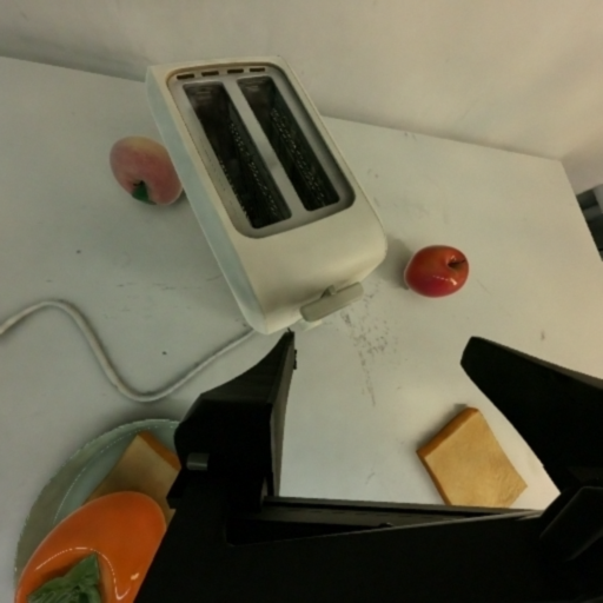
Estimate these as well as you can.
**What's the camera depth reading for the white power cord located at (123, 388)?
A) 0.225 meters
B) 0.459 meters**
A

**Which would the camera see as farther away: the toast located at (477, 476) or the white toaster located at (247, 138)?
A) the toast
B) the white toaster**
A

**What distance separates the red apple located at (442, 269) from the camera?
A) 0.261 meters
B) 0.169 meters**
A

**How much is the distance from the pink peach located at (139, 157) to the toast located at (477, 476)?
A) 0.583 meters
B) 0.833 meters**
A

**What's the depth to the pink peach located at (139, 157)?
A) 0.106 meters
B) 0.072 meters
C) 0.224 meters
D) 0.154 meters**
C

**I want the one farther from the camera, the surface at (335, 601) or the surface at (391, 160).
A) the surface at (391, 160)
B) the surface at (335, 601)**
A

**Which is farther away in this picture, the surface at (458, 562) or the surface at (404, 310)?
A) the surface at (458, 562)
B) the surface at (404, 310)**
B

